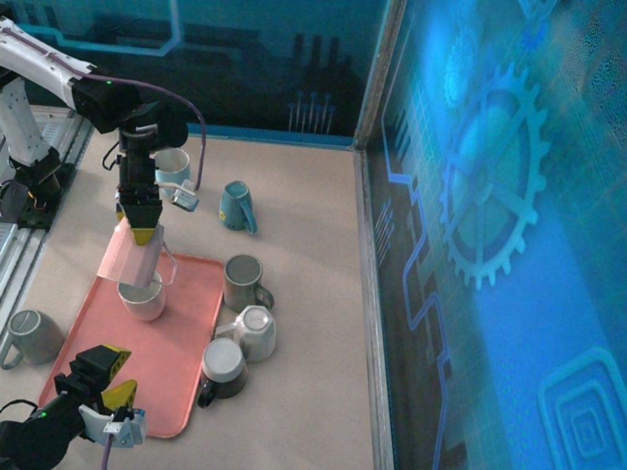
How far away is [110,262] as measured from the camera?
0.743 meters

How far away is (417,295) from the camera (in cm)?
83.4

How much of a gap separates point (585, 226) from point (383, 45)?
32.44 inches

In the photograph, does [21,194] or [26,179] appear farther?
[21,194]

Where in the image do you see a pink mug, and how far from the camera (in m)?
[138, 267], 0.750 m

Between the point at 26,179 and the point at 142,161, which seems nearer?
the point at 142,161

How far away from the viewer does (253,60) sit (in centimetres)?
118.1

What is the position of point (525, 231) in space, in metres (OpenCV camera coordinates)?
(0.228, -0.004, 0.509)

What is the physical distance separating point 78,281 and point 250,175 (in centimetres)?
48.0

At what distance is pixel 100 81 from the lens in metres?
0.726

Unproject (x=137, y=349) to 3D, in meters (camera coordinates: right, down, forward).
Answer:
(-0.344, 0.223, 0.925)

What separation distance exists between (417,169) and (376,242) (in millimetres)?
310

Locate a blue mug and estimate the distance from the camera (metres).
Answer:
(235, 210), 1.070 metres

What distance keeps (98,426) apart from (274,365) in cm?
39.7

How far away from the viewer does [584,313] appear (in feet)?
1.334

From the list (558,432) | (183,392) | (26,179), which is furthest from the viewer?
(26,179)

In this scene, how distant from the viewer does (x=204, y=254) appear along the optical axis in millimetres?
1076

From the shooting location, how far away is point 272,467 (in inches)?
32.73

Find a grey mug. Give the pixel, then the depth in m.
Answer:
(39,339), 0.836 m

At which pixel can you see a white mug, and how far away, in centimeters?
(256, 323), 87.4 centimeters

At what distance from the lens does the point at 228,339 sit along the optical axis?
33.63 inches
